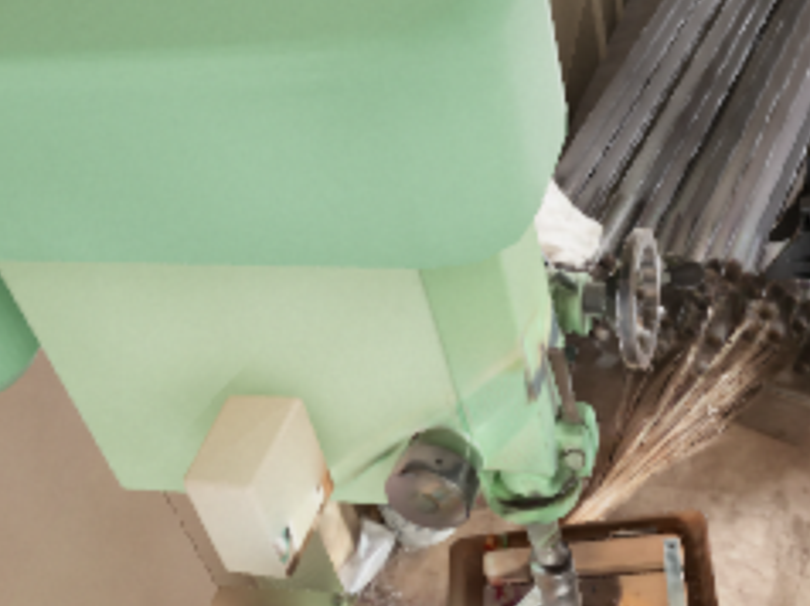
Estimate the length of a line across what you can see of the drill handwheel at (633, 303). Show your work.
Real size: about 13.2 cm
Opposite edges: (633, 228), (633, 367)
Size in the image = 367 - 228 = 139 px
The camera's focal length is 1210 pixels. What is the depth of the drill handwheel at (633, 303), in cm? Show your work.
Distance from the camera = focal length * real size / size in the image = 1210 * 13.2 / 139 = 114.9 cm
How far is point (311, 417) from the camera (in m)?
1.146
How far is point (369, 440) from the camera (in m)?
1.152
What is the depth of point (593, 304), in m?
1.175
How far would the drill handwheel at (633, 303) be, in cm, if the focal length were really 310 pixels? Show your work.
Distance from the camera = focal length * real size / size in the image = 310 * 13.2 / 139 = 29.4 cm
